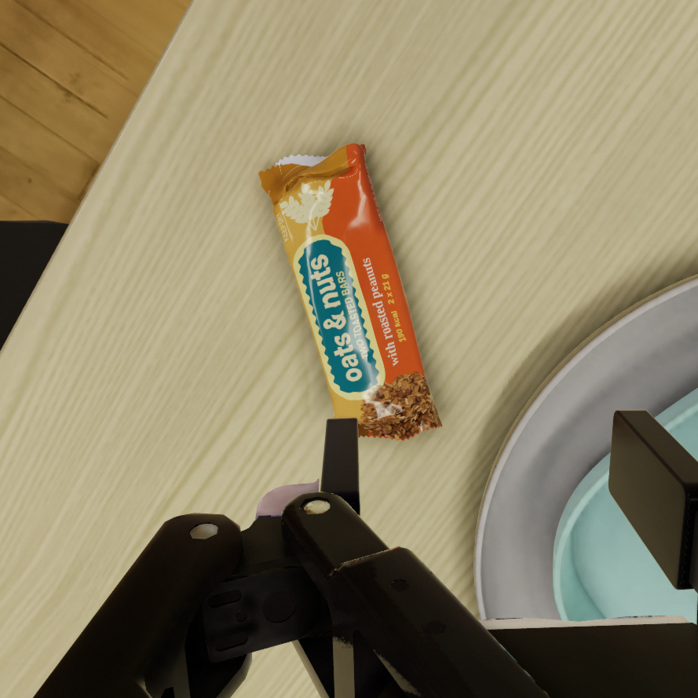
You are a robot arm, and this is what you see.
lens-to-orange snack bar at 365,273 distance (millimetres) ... 273
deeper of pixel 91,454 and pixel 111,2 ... pixel 111,2
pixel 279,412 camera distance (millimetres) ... 311
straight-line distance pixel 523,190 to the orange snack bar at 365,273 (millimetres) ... 72
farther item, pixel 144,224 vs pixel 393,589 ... pixel 144,224
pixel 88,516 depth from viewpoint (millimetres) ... 326
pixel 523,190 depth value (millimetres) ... 284
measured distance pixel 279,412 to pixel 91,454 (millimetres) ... 86
